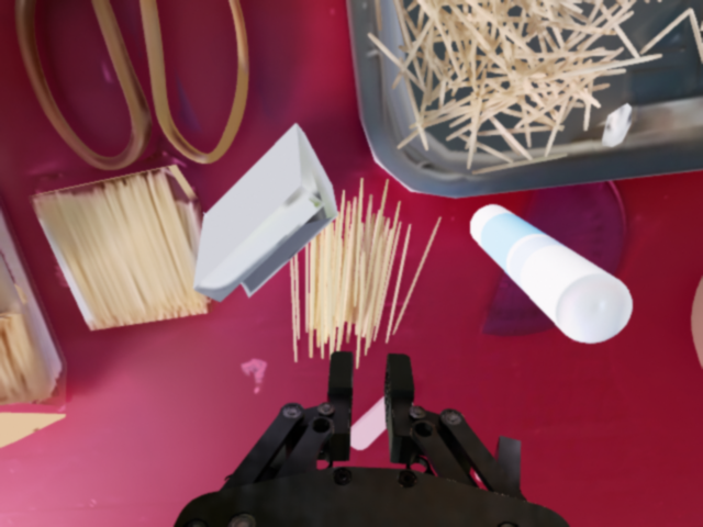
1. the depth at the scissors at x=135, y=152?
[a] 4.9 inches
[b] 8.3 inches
b
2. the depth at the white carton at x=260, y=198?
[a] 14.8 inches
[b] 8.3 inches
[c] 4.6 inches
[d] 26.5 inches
c
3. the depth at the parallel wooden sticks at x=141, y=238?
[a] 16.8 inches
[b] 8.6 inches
b
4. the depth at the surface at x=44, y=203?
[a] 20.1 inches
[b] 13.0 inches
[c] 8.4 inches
c
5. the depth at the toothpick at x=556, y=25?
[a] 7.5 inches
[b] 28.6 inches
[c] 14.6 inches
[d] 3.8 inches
a
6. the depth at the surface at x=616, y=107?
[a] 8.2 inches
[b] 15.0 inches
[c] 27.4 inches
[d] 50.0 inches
a
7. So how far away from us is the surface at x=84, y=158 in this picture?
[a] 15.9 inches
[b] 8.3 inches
b
